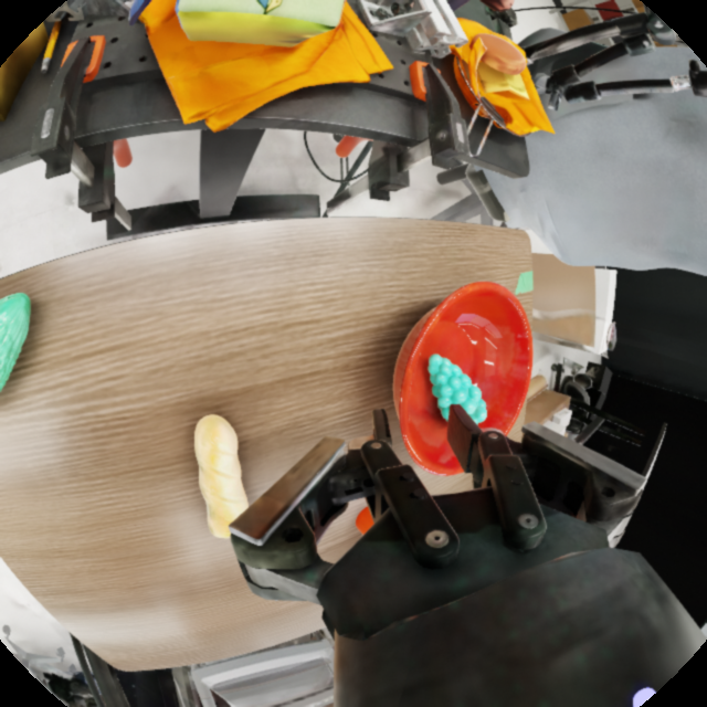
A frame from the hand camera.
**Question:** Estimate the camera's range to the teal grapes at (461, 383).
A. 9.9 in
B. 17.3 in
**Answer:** A

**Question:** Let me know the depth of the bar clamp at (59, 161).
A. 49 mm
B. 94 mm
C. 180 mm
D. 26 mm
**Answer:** B

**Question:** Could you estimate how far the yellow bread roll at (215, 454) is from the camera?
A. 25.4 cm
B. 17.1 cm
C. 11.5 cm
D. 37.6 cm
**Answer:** B

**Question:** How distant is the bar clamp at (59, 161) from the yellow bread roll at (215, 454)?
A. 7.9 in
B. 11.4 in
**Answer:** A

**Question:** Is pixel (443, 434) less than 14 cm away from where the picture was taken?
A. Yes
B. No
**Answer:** B

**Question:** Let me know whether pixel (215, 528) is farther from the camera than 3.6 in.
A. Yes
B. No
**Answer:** A

